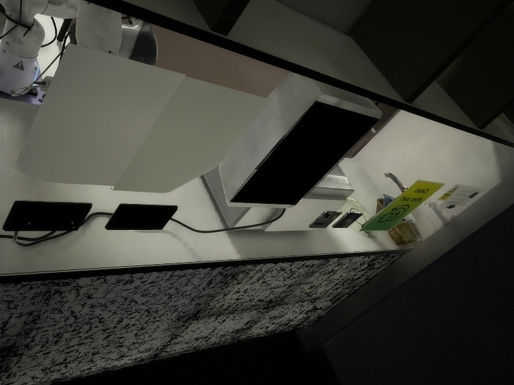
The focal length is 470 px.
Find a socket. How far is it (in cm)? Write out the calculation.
Position in the image: (52, 211)
Edge pixels: (8, 215), (86, 215)
Span in the image = 86 - 8 = 78 px
Physical span: about 14.2 cm
Distance from the camera = focal length * physical span / span in the image = 470 * 14.2 / 78 = 85.6 cm
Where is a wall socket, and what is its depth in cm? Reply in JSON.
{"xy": [145, 214], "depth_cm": 104.2}
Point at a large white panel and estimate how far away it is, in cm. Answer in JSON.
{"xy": [100, 141], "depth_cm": 81.7}
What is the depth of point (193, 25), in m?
0.710
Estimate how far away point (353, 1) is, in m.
1.184
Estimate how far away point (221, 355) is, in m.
2.331
